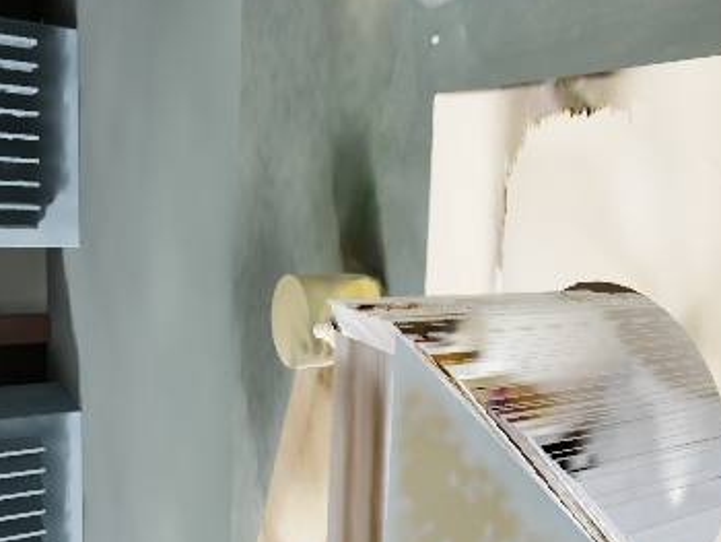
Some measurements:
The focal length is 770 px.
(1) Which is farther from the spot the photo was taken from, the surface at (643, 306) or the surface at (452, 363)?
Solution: The surface at (643, 306).
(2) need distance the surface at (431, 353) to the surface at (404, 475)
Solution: Approx. 32 mm.
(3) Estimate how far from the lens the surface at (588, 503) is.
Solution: Approx. 203 mm.
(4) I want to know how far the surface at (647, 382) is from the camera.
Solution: Approx. 229 mm.
